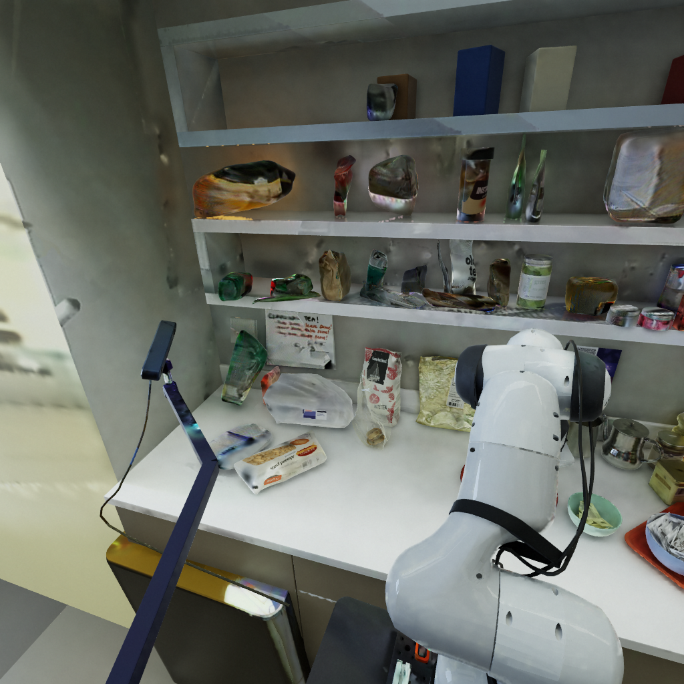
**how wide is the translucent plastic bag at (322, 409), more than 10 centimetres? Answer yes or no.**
yes

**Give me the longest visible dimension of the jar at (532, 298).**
12.0 centimetres

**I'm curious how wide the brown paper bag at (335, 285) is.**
9.8 centimetres

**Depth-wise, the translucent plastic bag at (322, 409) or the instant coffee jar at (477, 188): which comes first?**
the instant coffee jar

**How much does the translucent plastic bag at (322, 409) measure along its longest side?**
32.3 centimetres

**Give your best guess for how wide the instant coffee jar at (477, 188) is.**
7.0 centimetres

